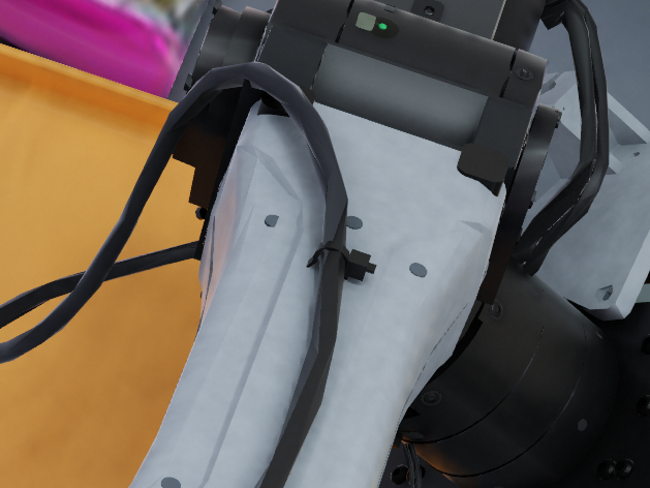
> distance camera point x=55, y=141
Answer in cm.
The depth is 128cm.
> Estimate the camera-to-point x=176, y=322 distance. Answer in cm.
The camera is 126cm from point x=176, y=322.
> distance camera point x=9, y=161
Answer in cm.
128cm or so.
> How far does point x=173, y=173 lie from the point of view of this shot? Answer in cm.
I'd say 128cm.
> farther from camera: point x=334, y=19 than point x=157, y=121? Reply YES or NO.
NO
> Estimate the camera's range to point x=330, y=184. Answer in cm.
Looks like 88cm.
